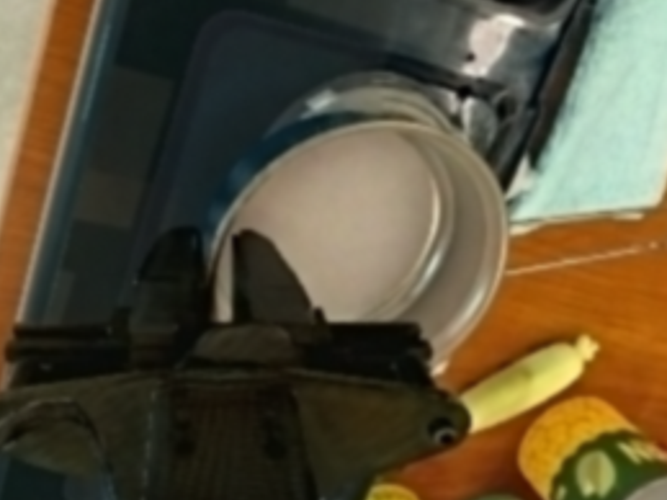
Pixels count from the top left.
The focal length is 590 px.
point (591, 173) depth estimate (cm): 31.7
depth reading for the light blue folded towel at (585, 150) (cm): 30.2
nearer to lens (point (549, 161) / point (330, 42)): point (330, 42)
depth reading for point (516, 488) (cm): 43.2
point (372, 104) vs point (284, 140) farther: point (372, 104)
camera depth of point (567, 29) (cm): 23.4
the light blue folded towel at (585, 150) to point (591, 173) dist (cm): 1.8
